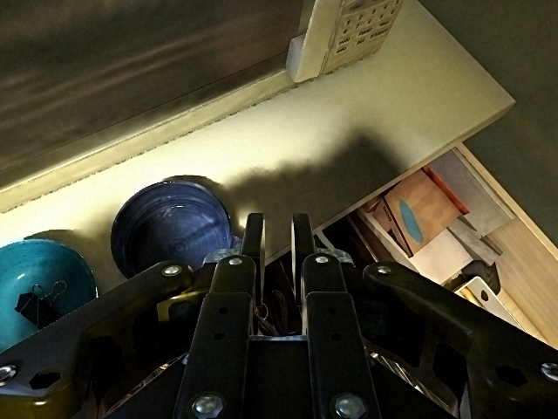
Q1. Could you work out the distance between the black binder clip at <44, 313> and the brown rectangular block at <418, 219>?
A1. 0.469 m

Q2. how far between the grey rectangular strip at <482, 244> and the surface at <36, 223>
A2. 0.579 m

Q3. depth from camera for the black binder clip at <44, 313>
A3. 0.363 m

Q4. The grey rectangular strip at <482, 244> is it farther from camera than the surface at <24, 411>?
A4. yep

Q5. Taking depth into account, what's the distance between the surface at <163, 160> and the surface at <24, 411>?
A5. 0.392 m

